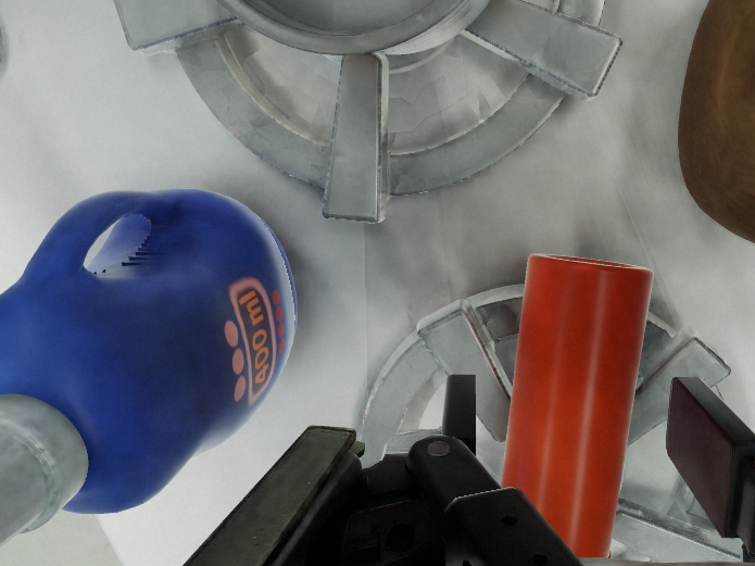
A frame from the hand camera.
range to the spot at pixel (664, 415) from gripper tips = 4.6cm
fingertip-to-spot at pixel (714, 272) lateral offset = right: 5.5cm
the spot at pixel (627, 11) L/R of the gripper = right
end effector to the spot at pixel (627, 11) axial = 4.7cm
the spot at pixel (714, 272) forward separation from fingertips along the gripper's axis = 4.9cm
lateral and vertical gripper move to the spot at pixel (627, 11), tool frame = right: 2.0cm, up: 10.5cm
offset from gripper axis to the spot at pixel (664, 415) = right: 3.5cm, down: 1.5cm
